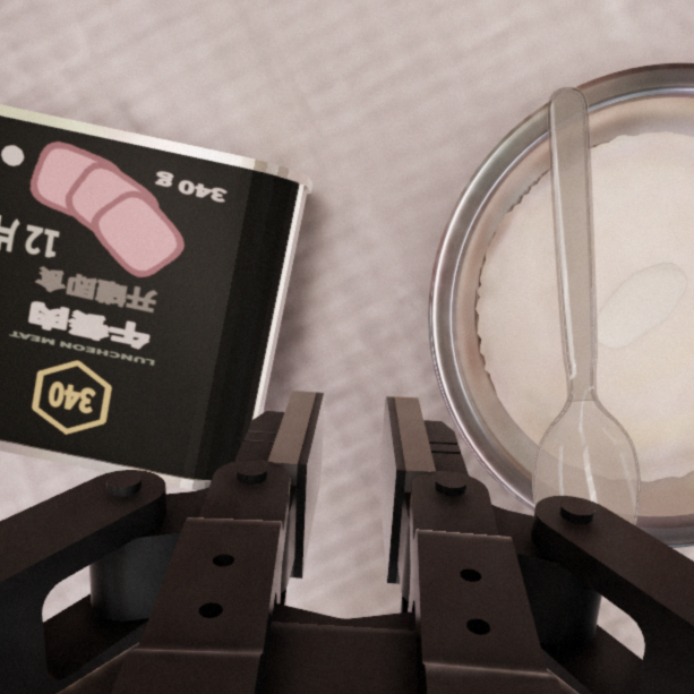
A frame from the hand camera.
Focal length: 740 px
Query: Guess how far the spoon @ (610, 473) is from the lens. (Unit: centimetres) Answer in a sentence.
Result: I'd estimate 21.0 cm.
Query: What distance is there between the spoon @ (610, 473) and pixel (506, 439) in centimetres? Answer in a sentence.
Result: I get 3.0 cm.
Query: Give me the depth of pixel (506, 439). (Unit: centimetres) Answer in a sentence.
Result: That's 21.9 cm.
Query: Pixel (511, 633) or pixel (26, 103), which one's closer? Answer in a sentence.
Result: Pixel (511, 633) is closer to the camera.
